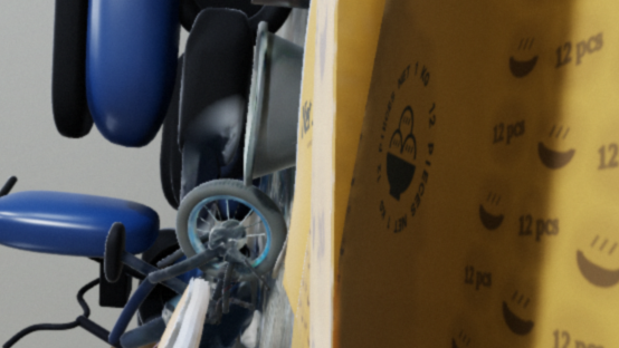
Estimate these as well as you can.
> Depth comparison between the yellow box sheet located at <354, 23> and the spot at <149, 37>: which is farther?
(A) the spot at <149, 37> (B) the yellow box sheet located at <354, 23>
(A)
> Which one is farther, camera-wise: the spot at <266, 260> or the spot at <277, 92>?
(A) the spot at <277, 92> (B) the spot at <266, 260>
(B)
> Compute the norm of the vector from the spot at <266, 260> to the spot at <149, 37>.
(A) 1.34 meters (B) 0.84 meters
(B)
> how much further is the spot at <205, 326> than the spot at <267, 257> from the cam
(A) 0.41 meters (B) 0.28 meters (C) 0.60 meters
(A)
